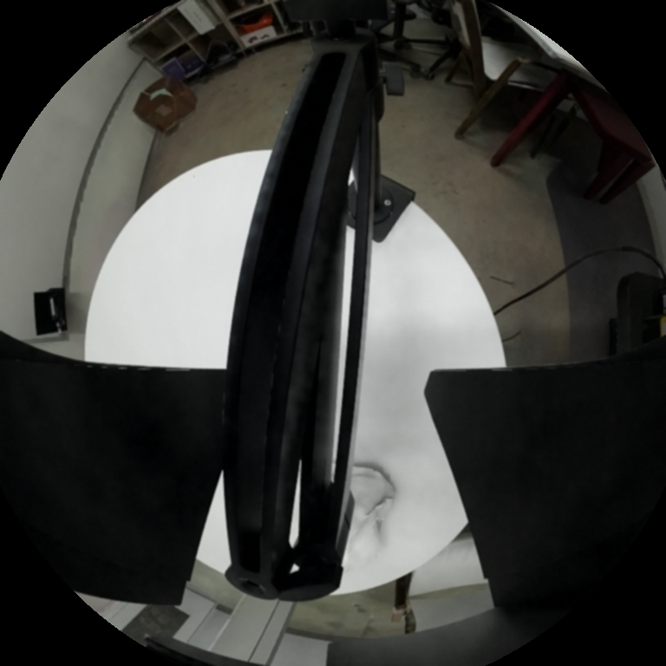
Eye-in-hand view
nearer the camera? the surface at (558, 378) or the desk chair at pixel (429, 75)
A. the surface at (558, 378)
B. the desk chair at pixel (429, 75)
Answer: A
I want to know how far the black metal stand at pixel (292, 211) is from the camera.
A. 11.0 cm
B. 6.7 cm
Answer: B
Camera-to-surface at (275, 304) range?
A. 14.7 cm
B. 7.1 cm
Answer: B
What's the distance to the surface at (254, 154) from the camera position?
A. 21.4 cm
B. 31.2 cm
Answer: B
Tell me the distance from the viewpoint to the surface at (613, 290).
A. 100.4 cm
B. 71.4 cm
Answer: B
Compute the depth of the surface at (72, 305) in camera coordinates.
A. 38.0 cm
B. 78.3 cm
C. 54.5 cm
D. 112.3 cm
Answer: B
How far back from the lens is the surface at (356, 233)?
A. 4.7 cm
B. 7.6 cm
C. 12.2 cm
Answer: B
